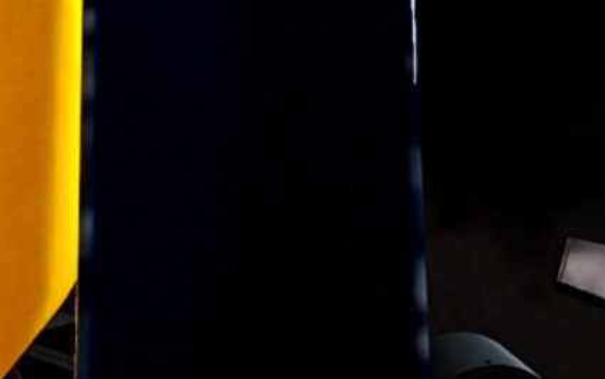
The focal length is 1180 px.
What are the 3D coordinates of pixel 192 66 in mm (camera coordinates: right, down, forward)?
(-12, -13, 126)

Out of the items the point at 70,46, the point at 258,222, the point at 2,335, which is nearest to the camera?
the point at 258,222

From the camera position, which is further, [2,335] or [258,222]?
[2,335]

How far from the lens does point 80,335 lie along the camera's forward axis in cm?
11.9

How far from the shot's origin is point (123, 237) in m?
0.121

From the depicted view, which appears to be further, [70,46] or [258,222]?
[70,46]

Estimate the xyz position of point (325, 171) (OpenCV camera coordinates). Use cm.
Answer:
(0.2, -0.2, 12.5)

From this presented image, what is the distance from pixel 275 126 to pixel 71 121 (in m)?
0.176

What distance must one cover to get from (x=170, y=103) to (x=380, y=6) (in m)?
0.025

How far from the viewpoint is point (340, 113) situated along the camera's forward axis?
0.414 ft

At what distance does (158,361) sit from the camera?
119 mm

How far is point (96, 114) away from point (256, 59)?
0.060ft

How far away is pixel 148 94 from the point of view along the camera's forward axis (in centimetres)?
12.5

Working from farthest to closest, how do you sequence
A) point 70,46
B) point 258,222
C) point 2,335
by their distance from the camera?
point 70,46 → point 2,335 → point 258,222

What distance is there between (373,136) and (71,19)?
178 millimetres

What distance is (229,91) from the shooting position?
0.126 meters

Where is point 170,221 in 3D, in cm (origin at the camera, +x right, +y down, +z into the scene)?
(-1.4, 0.3, 12.2)

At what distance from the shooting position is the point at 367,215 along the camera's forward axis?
124 millimetres

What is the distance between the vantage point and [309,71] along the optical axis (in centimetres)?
12.7

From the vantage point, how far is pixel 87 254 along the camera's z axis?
121 mm

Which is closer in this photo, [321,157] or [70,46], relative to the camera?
[321,157]
